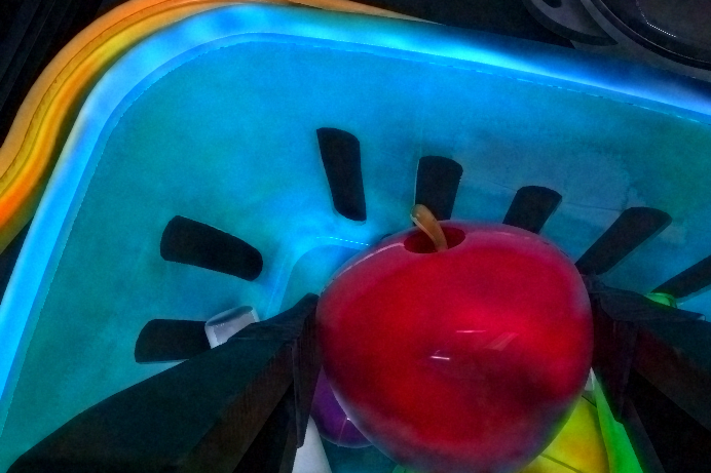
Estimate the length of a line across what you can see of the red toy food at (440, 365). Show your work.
Physical span ≈ 5.0 cm
Opposite edges: (329, 385), (593, 340)
Span in the image = √((593 - 329)² + (385 - 340)²) = 268 px
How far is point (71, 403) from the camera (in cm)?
17.1
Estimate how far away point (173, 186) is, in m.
0.191
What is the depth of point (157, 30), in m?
0.164
